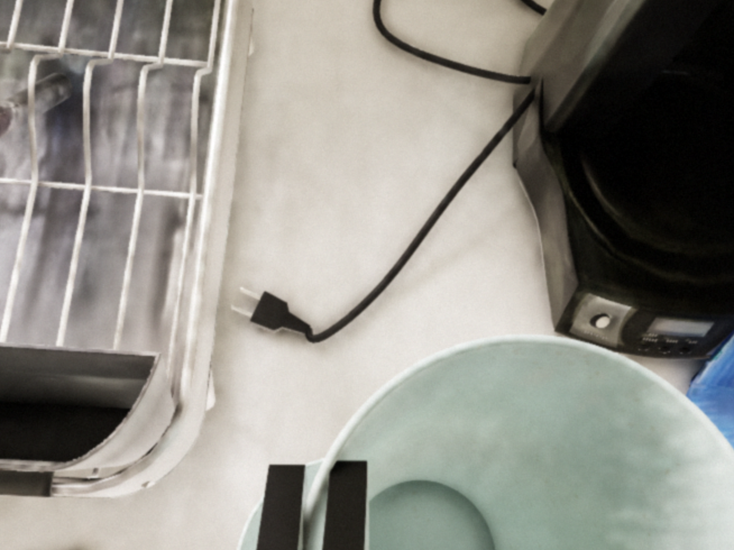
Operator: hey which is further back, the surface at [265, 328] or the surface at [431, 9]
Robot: surface at [431, 9]
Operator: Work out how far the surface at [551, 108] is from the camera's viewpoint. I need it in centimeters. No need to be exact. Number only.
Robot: 46
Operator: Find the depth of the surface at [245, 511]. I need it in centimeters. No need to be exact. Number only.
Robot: 44
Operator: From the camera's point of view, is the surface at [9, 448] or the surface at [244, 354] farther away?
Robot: surface at [244, 354]
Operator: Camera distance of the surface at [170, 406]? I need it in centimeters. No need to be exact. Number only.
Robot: 38
